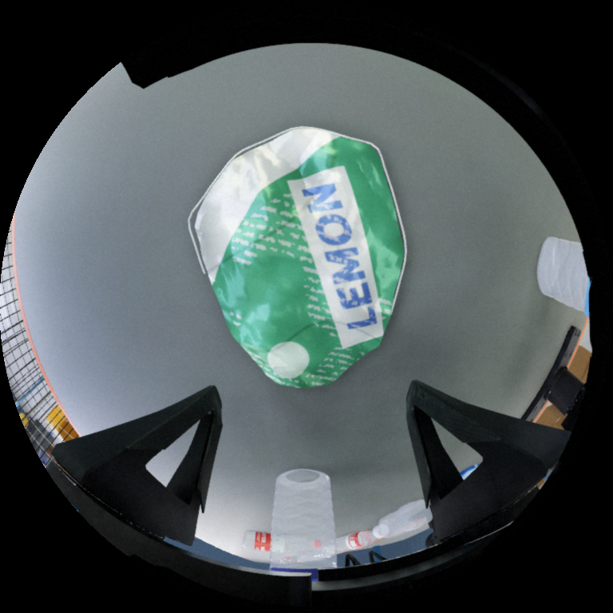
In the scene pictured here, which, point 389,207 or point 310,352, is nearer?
point 389,207

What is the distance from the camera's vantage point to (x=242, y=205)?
0.290 feet

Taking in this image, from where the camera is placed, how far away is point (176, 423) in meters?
0.057

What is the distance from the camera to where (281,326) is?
107 mm

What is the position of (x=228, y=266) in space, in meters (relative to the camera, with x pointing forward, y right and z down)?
(0.098, -0.038, -0.020)

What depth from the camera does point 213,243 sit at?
9.7 cm

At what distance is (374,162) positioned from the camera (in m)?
0.084

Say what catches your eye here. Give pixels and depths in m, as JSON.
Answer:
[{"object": "small translucent bottle", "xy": [385, 527], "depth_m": 0.255}, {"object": "clear bottle", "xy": [252, 537], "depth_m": 0.312}, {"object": "flattened green can", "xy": [289, 247], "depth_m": 0.092}]

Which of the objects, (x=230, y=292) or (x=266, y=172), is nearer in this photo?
(x=266, y=172)

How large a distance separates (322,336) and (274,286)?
0.123 feet

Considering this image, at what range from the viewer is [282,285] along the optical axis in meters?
0.099

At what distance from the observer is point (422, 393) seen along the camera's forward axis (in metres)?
0.077

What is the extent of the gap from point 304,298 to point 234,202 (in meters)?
0.058

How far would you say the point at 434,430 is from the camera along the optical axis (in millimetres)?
73

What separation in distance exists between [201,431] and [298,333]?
7.0cm

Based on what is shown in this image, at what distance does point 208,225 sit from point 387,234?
0.298ft

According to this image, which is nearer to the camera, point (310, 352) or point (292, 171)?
point (292, 171)

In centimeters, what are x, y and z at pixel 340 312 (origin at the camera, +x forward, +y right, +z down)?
(10.5, 1.7, 0.3)
